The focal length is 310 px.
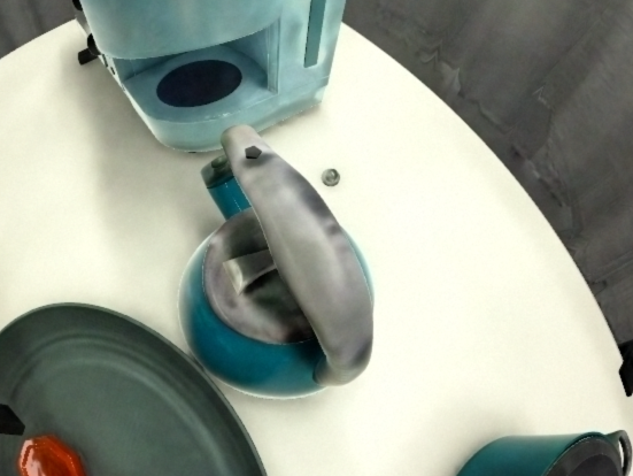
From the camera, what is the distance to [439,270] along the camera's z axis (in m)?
0.239

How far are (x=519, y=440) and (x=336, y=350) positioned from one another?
0.171 m

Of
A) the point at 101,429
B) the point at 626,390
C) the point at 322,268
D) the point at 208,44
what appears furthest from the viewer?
the point at 626,390

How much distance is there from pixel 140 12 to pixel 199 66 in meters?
0.192

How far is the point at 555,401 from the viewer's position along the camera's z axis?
19.3 centimetres

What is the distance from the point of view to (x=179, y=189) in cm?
24.4

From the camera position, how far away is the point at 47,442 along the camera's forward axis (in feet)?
0.388

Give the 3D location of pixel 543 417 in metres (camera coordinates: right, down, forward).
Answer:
(0.199, 0.152, 0.185)

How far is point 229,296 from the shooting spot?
0.129 meters

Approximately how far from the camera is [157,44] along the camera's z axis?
0.358ft

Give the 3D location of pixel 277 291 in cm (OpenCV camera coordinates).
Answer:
(-1.7, 2.3, 13.2)

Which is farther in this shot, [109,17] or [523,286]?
[523,286]

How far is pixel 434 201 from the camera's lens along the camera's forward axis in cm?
27.3

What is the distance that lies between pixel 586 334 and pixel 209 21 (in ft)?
1.318

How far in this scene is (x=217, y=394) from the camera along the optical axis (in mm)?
141

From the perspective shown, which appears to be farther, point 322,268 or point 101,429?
point 101,429

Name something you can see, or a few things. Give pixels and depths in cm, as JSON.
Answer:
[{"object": "orange-red octagonal dish", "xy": [46, 461], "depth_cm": 11.2}, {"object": "blue kettle", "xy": [331, 302], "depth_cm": 9.1}]

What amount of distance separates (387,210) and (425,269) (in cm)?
5.9
